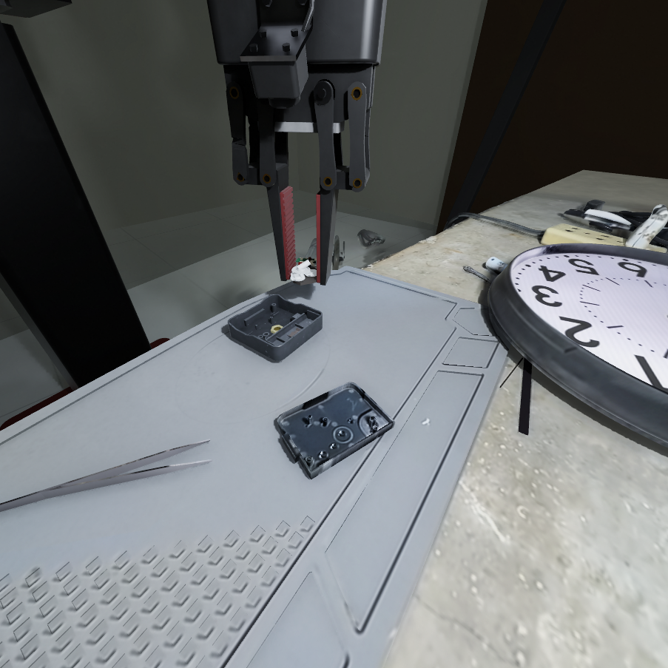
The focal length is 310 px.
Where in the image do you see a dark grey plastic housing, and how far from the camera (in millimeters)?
(257, 320), 261 millimeters

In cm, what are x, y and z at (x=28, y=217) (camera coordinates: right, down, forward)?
(-46.7, -17.8, 45.3)

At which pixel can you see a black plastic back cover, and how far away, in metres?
(349, 428), 0.179 metres

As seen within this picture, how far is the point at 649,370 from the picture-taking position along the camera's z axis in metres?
0.198

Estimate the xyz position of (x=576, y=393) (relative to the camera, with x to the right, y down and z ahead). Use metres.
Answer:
(0.148, 0.036, 0.196)

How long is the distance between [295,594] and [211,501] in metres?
0.056

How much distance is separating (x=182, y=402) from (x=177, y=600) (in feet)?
0.341

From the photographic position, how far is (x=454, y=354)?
0.784 ft

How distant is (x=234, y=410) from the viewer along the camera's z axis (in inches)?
7.49

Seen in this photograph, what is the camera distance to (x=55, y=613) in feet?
0.368

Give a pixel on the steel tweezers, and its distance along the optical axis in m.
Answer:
(66,487), 0.143 m

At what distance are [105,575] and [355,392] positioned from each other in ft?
0.481

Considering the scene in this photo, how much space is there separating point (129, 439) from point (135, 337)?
0.588 meters

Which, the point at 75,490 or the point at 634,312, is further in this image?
the point at 634,312

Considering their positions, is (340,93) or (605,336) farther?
(605,336)

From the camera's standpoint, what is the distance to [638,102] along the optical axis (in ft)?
3.580

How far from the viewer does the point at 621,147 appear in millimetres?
1161

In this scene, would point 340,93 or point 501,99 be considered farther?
point 501,99

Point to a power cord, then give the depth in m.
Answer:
(488, 220), 0.498 m

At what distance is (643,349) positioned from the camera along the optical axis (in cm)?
21.4

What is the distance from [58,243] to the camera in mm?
494
